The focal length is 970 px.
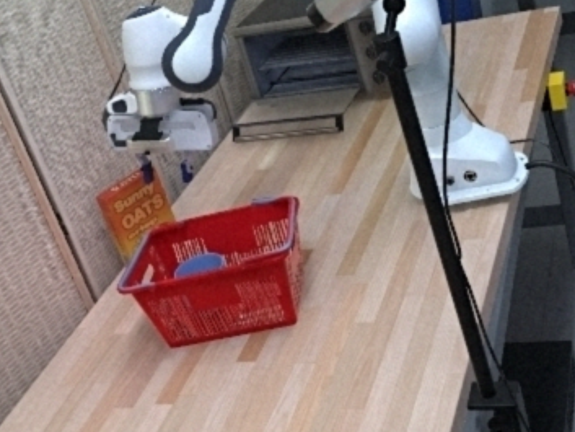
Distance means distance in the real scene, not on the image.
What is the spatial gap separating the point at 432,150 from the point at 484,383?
567 mm

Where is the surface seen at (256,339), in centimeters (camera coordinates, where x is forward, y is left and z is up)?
(162.0, 5.1, -20.4)

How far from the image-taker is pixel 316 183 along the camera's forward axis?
80.79 inches

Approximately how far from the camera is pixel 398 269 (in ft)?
5.507

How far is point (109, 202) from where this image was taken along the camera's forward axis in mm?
1875

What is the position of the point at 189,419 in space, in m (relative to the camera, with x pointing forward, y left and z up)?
(1.489, 0.148, -0.309)

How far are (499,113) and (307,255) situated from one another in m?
0.581

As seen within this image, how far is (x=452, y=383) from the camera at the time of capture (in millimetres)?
1388

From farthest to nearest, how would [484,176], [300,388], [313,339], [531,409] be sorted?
1. [531,409]
2. [484,176]
3. [313,339]
4. [300,388]

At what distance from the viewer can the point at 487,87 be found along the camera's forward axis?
2.222m

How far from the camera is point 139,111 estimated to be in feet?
5.528

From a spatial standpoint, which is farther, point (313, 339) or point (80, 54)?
point (80, 54)

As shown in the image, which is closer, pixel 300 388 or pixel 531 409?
pixel 300 388

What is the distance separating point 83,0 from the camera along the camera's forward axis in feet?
6.439

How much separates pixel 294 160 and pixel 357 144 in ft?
0.481

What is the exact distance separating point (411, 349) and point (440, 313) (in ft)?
0.299

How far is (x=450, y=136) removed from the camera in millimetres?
1755

